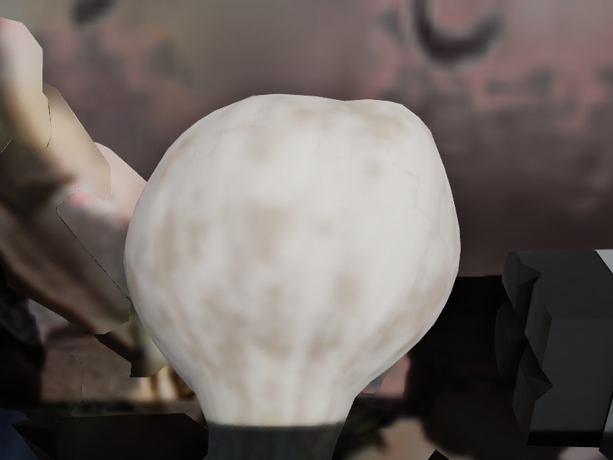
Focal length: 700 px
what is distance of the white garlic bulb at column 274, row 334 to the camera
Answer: 8.0 cm
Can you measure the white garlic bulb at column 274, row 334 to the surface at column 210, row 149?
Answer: 2.2 cm
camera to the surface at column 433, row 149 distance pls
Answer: 8.1 cm
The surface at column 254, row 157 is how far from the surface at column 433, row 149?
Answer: 2.2 cm
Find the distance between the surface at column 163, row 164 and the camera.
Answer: 8.5 cm
